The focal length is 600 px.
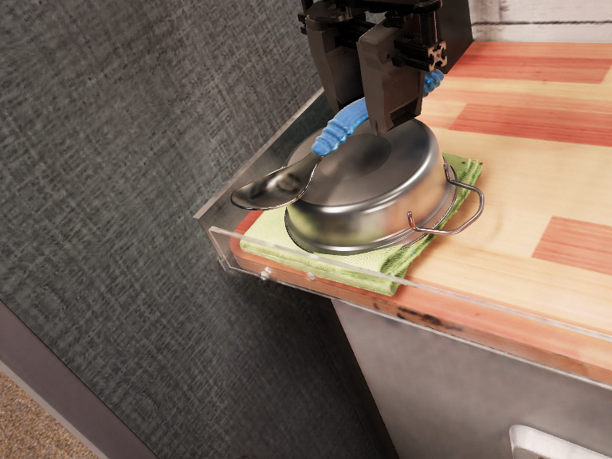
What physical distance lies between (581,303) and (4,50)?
0.29m

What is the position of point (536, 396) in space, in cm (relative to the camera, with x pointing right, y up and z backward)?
(11.8, -8.6, -30.7)

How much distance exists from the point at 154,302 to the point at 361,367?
0.14m

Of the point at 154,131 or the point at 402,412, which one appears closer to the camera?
the point at 154,131

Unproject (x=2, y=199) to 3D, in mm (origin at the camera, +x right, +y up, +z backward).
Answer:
(-147, 14, -290)

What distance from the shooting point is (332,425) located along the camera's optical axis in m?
0.55

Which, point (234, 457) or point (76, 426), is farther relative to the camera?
point (234, 457)

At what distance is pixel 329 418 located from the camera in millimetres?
540

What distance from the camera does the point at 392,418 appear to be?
439mm

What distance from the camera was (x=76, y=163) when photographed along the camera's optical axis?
31.7cm

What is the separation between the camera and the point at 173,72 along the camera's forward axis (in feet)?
1.17

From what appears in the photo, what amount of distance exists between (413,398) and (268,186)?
0.606 ft

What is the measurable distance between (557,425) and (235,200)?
0.674 feet

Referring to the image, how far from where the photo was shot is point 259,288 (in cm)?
44.3

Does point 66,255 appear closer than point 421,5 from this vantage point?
No

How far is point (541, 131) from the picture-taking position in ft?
1.14

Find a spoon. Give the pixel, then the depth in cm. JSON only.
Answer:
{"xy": [280, 182], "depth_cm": 30.1}

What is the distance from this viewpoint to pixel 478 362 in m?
0.32
